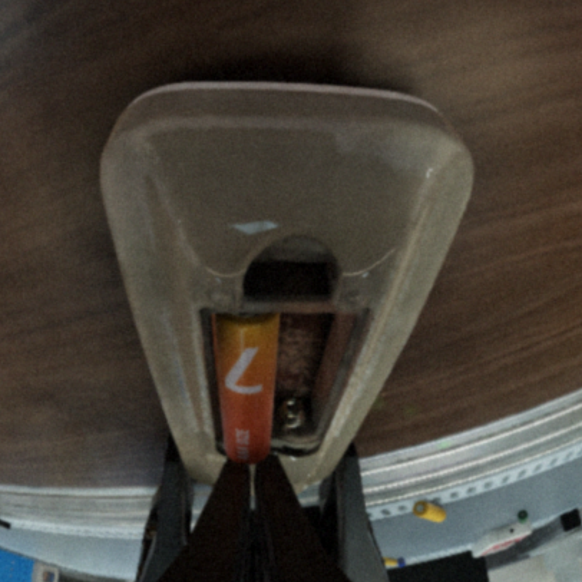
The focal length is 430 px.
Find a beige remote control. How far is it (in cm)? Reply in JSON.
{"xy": [254, 198], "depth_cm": 4.7}
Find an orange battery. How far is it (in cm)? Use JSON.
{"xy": [251, 356], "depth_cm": 6.5}
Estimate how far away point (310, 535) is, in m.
0.059
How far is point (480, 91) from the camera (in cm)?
6.0
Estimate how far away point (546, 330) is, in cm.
10.5
